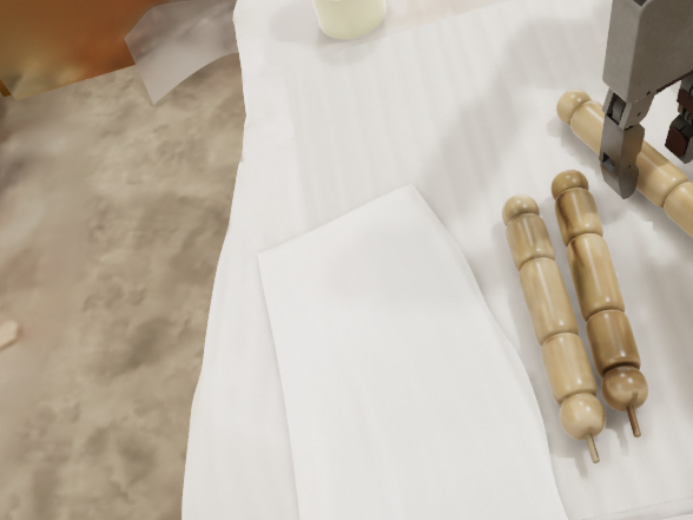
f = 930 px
How far off is the greyish-white thin sheet at (x=200, y=28) from whoever took this picture? No need to be exact. Depth: 247 centimeters.
How far from the camera would you say the light brown wooden spindle at (x=664, y=186) is? No need to be exact. Maybe 109 centimeters.
What's the as-the-crow-flies distance from the light brown wooden spindle at (x=664, y=186) to the greyish-white thin sheet at (x=200, y=28)? No need to be exact. 164 centimeters or so.
